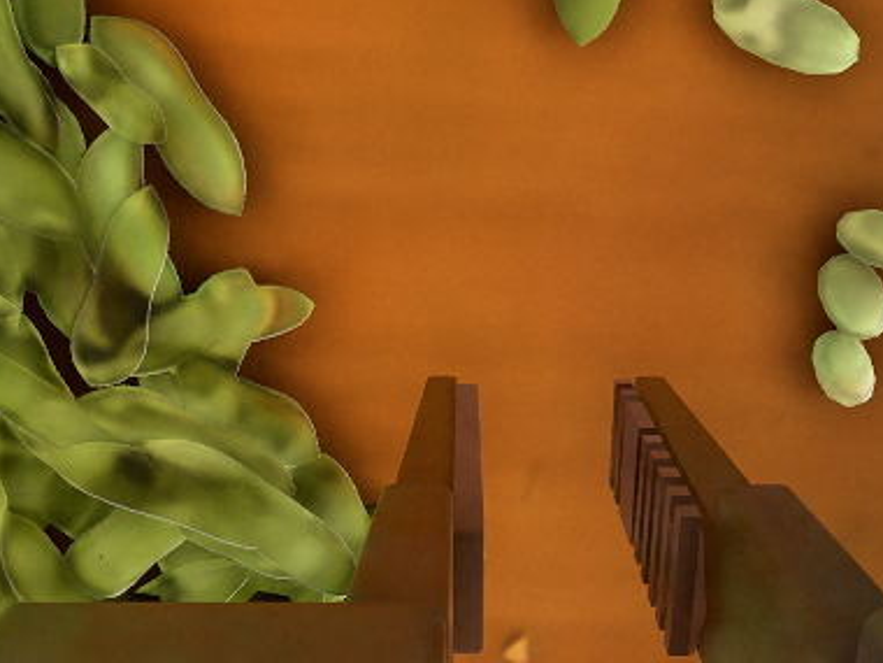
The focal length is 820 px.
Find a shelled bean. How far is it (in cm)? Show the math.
Location: (821, 40)
Edges: (727, 33), (854, 33)
Size in pixels = 854 - 727 = 127 px
Real size ≈ 2.0 cm
Distance from the camera = focal length × real size / size in pixels = 820 × 2.0 / 127 = 12.9 cm
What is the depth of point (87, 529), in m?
0.154
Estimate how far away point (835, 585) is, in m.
0.061
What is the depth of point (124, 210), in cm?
12.9
